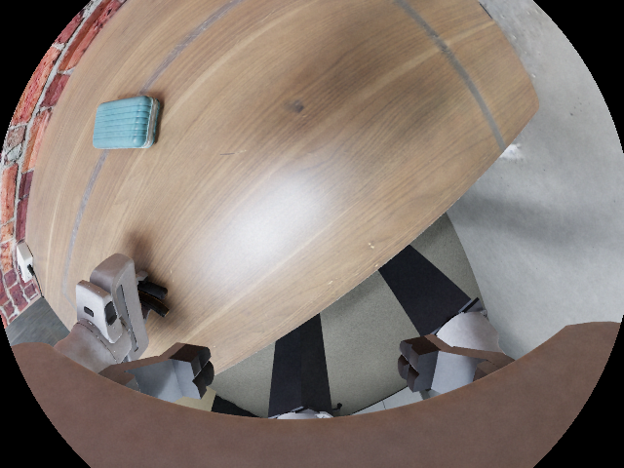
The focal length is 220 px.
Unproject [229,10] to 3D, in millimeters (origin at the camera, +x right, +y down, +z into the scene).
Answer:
(-125, -339, 196)

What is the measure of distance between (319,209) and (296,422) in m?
0.283

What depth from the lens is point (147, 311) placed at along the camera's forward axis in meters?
0.325

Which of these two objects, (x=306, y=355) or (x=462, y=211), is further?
(x=462, y=211)

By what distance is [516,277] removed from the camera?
80.3cm

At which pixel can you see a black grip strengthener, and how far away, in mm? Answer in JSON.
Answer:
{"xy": [161, 293], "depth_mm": 311}

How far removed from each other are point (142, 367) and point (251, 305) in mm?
314

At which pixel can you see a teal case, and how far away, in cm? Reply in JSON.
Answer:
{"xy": [129, 121], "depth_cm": 20.0}

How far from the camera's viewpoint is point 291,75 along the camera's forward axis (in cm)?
24.3

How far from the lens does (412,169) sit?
11.46 inches

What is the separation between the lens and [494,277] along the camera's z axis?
1064mm

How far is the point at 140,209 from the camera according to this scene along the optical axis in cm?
28.7

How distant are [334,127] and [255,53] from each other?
158 mm

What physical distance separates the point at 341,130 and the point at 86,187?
1.572 ft

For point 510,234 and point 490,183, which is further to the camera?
point 510,234

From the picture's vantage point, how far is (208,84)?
238 mm

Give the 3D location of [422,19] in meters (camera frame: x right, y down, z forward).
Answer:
(0.181, -0.352, 0.207)

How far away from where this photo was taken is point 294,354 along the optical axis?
26.74 inches

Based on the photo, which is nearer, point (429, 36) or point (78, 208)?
point (429, 36)
